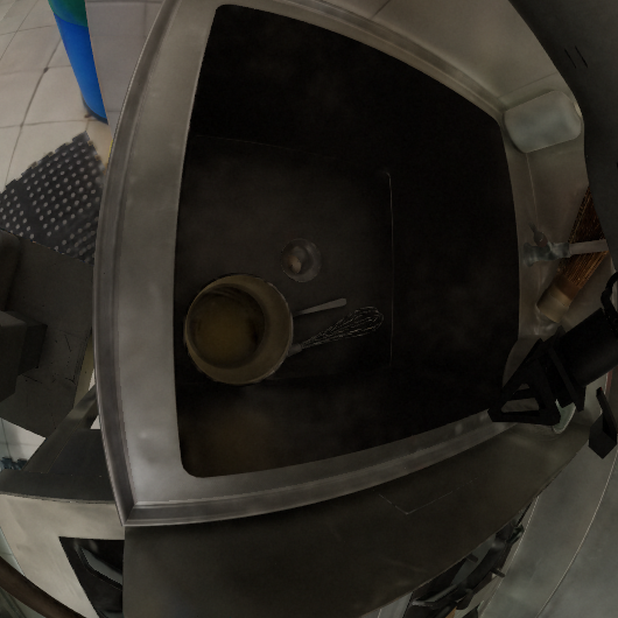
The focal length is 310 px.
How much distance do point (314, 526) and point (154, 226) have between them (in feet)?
0.976

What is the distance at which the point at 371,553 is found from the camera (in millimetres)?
203

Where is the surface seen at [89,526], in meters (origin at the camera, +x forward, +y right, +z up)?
(0.211, -0.228, -0.229)

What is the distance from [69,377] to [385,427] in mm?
758

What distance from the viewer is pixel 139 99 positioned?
0.665 feet

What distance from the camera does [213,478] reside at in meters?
0.243

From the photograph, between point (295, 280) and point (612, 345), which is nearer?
point (612, 345)

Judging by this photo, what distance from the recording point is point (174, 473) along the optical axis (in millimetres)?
227

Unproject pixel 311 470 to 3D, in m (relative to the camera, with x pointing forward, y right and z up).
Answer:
(0.284, 0.004, -0.162)

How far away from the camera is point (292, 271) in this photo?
0.661m

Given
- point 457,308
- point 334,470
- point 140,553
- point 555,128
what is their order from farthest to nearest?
1. point 457,308
2. point 555,128
3. point 334,470
4. point 140,553

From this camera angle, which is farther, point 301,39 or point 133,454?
point 301,39

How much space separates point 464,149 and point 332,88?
302 mm

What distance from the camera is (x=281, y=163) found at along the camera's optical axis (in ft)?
2.047

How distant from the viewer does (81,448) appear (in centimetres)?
32.9

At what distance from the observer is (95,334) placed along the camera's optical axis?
0.621 feet

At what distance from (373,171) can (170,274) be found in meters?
0.651
